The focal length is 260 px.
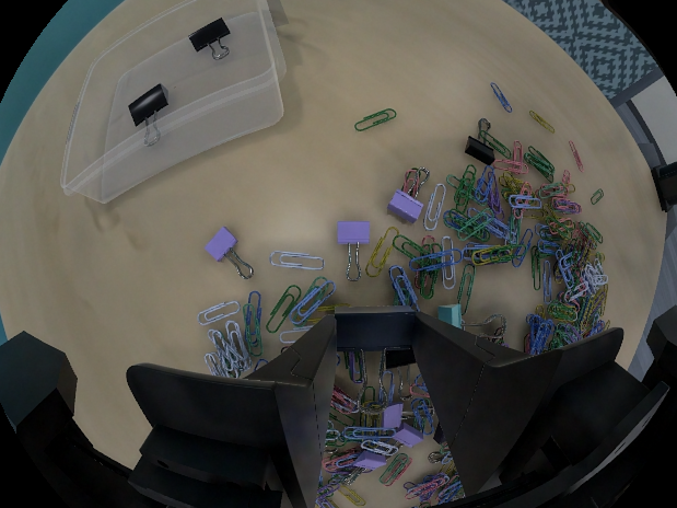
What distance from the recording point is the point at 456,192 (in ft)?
0.42

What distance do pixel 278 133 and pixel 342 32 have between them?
107mm

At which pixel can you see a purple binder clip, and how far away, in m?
(389, 422), 0.116 m

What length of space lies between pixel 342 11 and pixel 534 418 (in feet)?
0.88

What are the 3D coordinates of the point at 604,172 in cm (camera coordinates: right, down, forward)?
(25.0, -7.6, 13.8)

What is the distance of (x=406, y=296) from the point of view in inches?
4.91

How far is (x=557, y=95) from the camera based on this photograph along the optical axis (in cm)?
14.4

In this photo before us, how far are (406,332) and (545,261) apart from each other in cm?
11.4

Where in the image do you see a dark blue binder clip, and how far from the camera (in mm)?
(384, 331), 98 mm

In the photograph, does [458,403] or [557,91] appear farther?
[557,91]

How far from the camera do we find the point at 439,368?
73 millimetres

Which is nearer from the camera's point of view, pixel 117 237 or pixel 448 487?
pixel 448 487

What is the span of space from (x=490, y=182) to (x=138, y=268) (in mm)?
226

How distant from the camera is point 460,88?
0.463 ft

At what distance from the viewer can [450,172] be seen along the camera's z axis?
13.5 cm

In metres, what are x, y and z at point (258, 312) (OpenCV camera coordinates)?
(-0.041, 0.030, 0.126)

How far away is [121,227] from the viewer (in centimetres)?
13.2

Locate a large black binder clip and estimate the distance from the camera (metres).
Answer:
(218, 33), 0.137 metres

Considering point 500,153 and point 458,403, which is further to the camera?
point 500,153

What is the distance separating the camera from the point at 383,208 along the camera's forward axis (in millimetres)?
133
